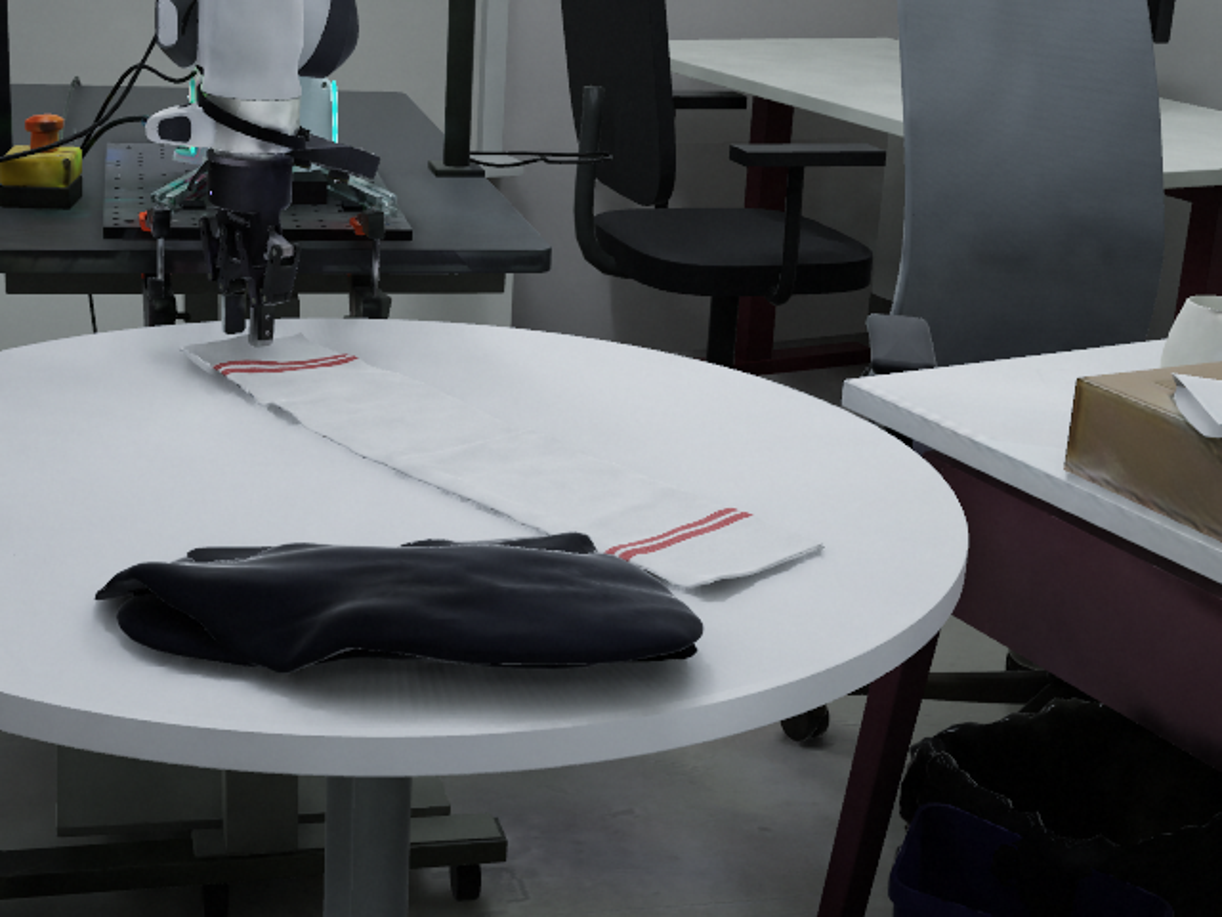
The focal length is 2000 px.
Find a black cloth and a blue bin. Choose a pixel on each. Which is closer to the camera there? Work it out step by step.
Black cloth: at (550, 595), depth ≈ 122.9 cm
Blue bin: at (940, 851), depth ≈ 187.6 cm
Compare the depths: 122.9 < 187.6
Closer to the camera: black cloth
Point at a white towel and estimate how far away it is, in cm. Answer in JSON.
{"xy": [514, 467], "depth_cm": 157.1}
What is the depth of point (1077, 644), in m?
1.662
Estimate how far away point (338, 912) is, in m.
1.654
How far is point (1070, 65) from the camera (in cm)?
258.1
